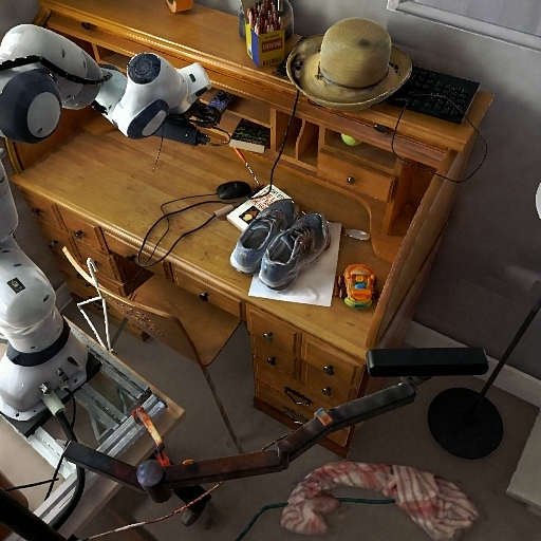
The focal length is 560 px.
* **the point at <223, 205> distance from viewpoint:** 1.65 meters
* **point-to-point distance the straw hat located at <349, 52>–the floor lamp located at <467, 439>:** 1.39 meters
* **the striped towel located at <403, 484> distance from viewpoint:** 1.85 meters
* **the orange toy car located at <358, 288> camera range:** 1.38 meters
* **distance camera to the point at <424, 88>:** 1.24 meters
